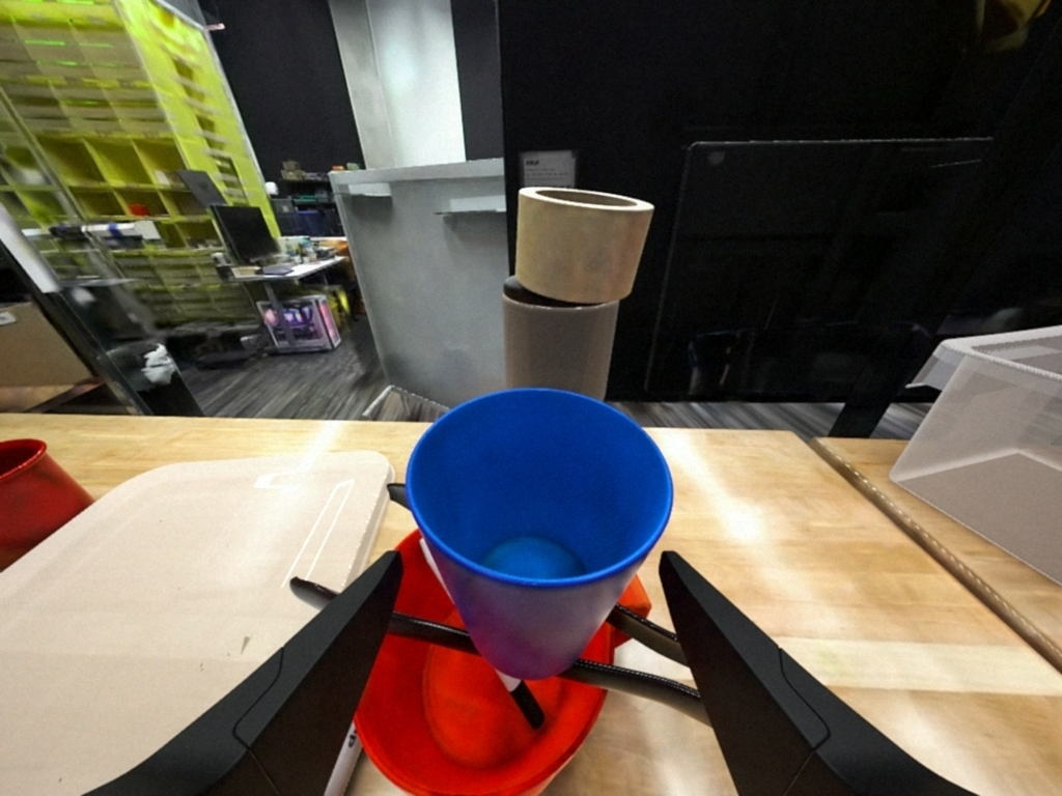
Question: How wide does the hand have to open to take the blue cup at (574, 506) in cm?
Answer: 7.5cm

